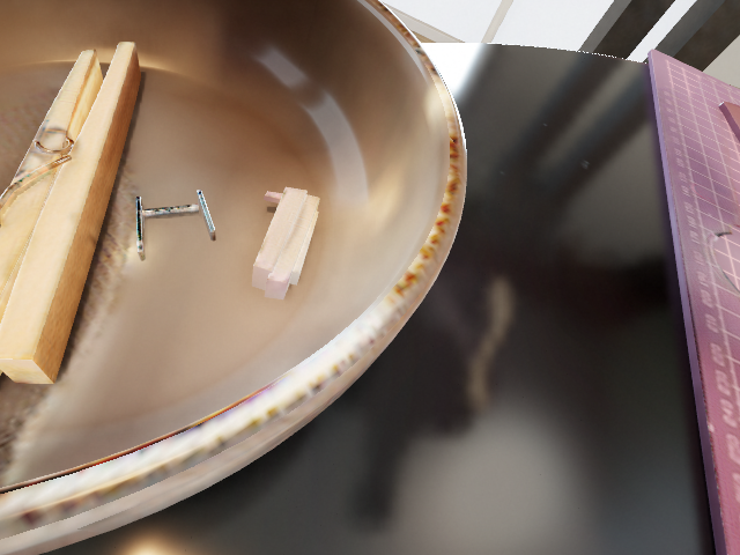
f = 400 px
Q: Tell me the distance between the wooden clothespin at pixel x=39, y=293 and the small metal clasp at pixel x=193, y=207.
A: 2.9 centimetres
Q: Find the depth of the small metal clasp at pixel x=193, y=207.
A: 7.2 centimetres
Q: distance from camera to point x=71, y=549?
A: 5.9 centimetres
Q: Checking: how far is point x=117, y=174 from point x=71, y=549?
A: 6.3 centimetres
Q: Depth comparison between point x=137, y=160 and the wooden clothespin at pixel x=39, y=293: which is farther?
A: point x=137, y=160
